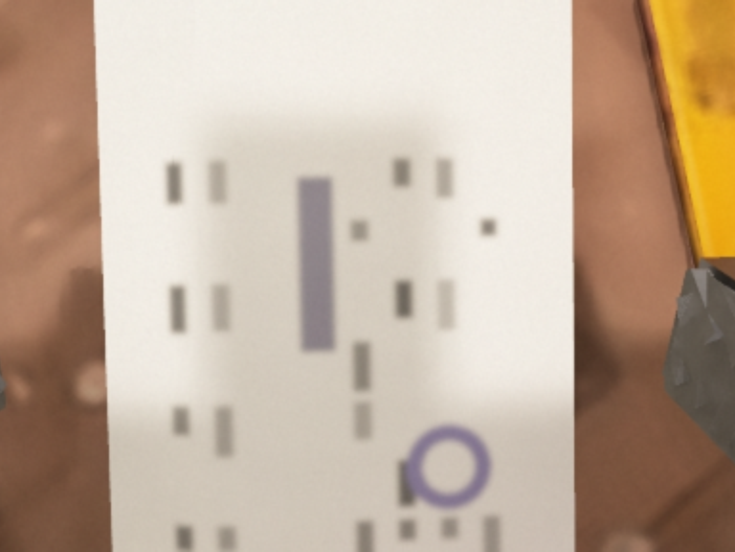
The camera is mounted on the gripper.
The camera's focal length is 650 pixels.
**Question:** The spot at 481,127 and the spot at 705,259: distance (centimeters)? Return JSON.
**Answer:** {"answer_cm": 2.8}

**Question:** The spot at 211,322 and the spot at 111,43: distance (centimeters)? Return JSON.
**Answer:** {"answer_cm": 3.4}

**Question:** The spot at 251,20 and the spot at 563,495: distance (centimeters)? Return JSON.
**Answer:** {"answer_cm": 6.6}

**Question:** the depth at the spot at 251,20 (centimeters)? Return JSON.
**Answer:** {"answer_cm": 7.3}

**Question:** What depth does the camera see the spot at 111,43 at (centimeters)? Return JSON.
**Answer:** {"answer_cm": 7.4}

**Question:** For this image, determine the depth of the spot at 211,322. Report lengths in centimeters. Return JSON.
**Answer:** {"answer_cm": 7.4}

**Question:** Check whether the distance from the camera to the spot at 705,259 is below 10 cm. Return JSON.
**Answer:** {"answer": true}

